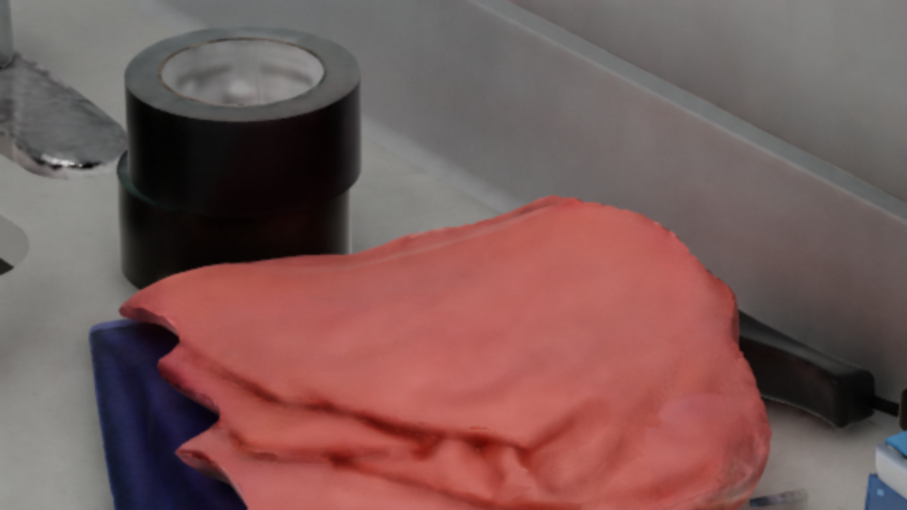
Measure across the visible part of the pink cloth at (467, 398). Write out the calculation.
Physical size ≈ 24.8 cm
Opposite edges: (179, 458), (738, 343)
Apparent size = sqrt((738 - 179)^2 + (458 - 343)^2) = 571 px
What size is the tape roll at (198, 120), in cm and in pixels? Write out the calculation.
Physical size ≈ 11.1 cm
Opposite edges: (126, 123), (360, 119)
Apparent size = sqrt((360 - 126)^2 + (123 - 119)^2) = 234 px
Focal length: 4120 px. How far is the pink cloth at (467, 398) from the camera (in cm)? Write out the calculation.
Depth = focal length * physical size / apparent size = 4120 * 24.8 / 571 = 178.9 cm
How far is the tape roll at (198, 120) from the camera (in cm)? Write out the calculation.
Depth = focal length * physical size / apparent size = 4120 * 11.1 / 234 = 195.4 cm
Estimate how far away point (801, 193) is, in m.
1.896
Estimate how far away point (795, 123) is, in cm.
190.6
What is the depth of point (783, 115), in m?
1.911
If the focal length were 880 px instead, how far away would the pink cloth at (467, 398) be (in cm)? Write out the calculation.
Depth = focal length * physical size / apparent size = 880 * 24.8 / 571 = 38.2 cm
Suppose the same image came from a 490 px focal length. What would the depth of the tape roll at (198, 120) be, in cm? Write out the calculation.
Depth = focal length * physical size / apparent size = 490 * 11.1 / 234 = 23.2 cm
